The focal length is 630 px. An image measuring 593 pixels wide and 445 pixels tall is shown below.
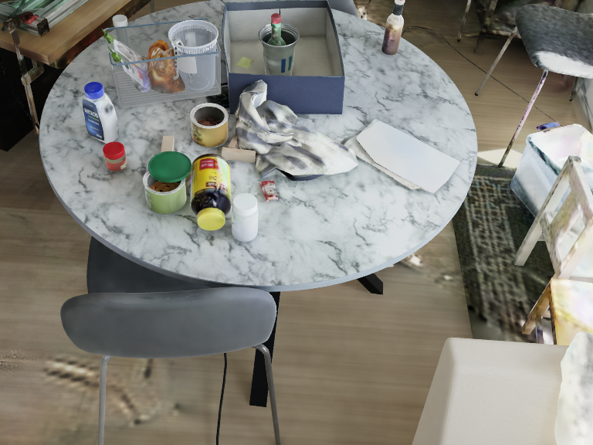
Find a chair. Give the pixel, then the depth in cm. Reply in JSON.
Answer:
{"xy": [126, 327], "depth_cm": 119.2}

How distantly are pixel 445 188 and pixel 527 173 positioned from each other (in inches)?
44.12

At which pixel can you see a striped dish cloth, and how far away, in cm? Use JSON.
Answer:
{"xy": [333, 158], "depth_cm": 142.1}

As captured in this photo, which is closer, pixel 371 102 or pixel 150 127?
pixel 150 127

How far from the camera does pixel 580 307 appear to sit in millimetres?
1798

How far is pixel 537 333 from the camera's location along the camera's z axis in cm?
193.2

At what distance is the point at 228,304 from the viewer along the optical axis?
115.4 centimetres

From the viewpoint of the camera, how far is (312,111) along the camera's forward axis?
1.553 metres

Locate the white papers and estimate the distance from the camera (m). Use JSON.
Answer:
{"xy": [410, 157], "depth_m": 1.460}

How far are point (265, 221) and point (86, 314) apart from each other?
1.296 feet

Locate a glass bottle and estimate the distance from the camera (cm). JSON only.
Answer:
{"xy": [391, 26], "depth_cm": 167.9}

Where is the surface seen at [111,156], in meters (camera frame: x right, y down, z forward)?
(-0.390, -0.139, 1.348)

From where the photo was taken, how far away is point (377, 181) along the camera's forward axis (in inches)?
55.94

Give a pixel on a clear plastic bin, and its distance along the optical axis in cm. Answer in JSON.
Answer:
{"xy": [184, 79], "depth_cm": 152.0}

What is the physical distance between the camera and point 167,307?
1121mm

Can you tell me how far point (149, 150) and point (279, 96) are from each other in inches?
12.96

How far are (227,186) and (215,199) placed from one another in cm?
5.2

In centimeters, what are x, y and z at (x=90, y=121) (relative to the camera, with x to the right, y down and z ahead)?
(-45.5, -22.3, 141.3)

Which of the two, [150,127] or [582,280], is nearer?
[150,127]

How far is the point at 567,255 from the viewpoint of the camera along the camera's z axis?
72.12 inches

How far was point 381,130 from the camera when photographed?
59.91 inches

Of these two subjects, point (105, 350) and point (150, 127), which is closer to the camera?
point (105, 350)
